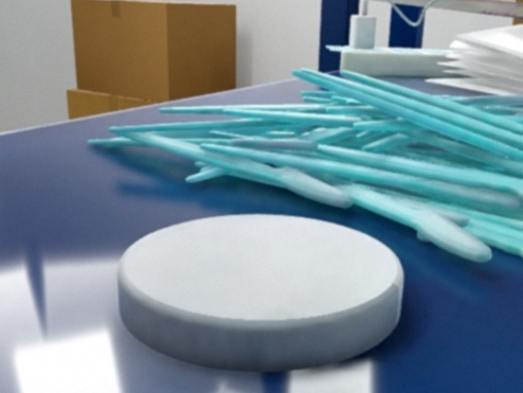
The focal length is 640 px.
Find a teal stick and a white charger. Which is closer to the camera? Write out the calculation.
Teal stick: at (249, 168), depth ≈ 29.0 cm
White charger: at (365, 38), depth ≈ 80.4 cm
Depths: 29.0 < 80.4
Answer: teal stick
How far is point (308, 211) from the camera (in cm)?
26.7
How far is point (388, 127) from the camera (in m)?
0.278
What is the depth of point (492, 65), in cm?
66.4
